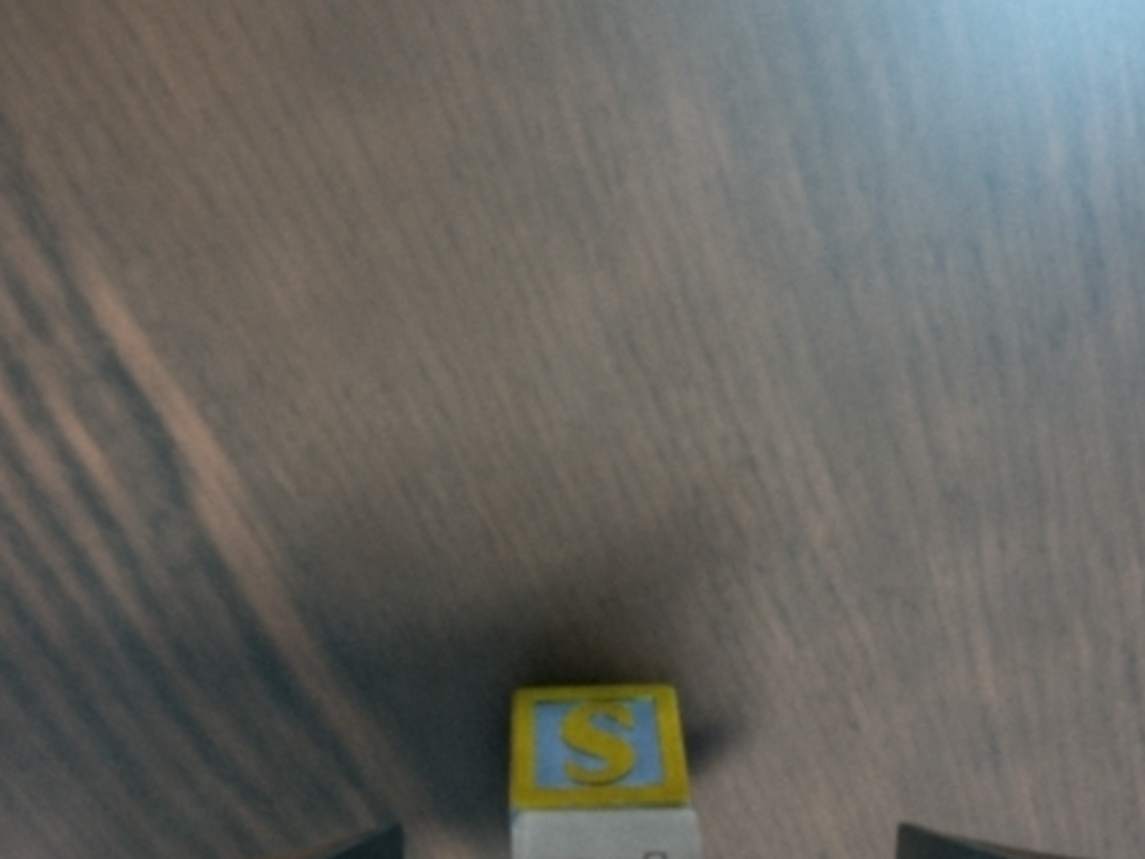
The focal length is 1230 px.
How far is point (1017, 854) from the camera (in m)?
0.162
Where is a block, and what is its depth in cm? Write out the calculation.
Pixel: (558, 774)
Edge pixels: (510, 772), (684, 762)
Size in pixels = √((684 - 510)² + (772 - 762)²) = 174 px
Real size ≈ 3.0 cm
Distance = focal length × real size / size in pixels = 1230 × 3.0 / 174 = 21.2 cm
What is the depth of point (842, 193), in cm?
18.6
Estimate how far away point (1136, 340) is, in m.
0.201
